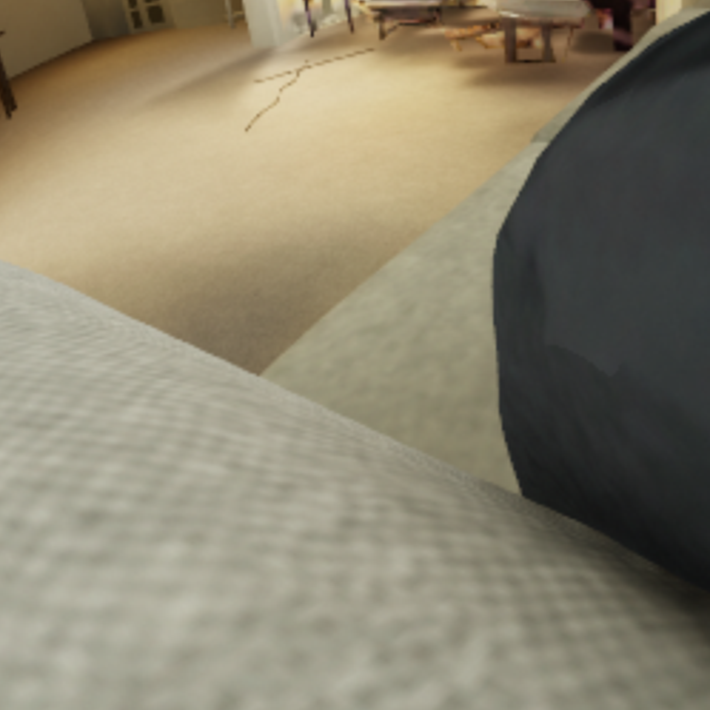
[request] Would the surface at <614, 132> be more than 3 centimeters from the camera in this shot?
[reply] yes
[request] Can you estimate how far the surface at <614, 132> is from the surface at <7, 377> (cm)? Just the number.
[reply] 8.6
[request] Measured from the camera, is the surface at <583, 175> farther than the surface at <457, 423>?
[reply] no
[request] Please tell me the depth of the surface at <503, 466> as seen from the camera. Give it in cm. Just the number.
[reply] 32.7
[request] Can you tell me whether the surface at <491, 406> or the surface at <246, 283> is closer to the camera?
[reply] surface at <491, 406>
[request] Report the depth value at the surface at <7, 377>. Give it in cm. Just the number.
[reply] 7.6
